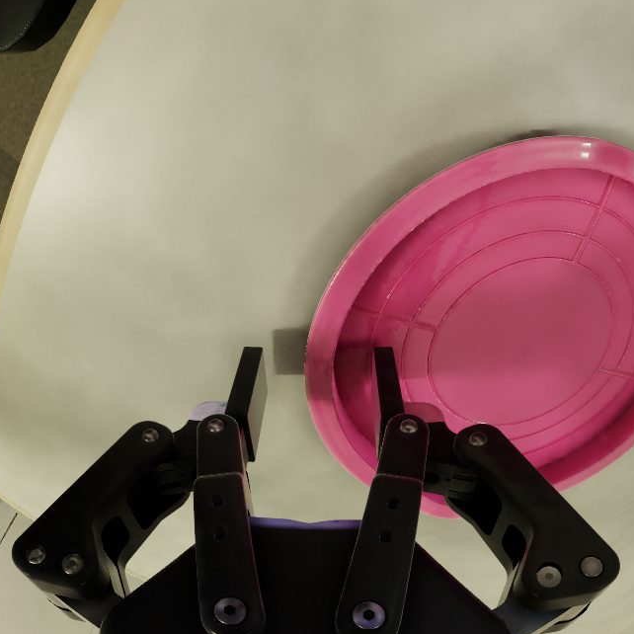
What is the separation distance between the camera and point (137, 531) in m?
0.110

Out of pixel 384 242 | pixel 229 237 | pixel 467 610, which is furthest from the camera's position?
pixel 229 237

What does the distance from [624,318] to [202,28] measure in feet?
0.644

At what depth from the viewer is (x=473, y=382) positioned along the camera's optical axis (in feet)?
0.575

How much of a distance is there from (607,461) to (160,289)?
0.721ft

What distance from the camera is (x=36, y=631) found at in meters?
0.990

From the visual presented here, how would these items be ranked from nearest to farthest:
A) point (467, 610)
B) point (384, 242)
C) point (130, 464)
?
point (467, 610) < point (130, 464) < point (384, 242)

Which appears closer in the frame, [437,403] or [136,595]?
[136,595]

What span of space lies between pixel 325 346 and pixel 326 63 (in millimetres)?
92

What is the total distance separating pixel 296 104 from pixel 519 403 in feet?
0.500

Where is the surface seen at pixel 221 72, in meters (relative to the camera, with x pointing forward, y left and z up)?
(0.123, 0.031, 0.076)

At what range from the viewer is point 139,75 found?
0.407 ft

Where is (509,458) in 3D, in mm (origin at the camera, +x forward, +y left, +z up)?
(105, -49, -38)

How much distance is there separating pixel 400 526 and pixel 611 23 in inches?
6.50

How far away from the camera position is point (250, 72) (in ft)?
0.403

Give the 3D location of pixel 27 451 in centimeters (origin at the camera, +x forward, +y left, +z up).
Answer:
(22.9, 17.8, -9.0)

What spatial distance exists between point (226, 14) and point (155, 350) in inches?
5.17

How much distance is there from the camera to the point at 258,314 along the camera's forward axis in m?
0.167

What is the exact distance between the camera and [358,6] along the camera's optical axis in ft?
0.363

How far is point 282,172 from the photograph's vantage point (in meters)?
0.139

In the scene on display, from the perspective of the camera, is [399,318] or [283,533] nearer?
[283,533]

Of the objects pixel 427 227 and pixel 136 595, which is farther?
pixel 427 227

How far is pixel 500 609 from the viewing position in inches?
3.03
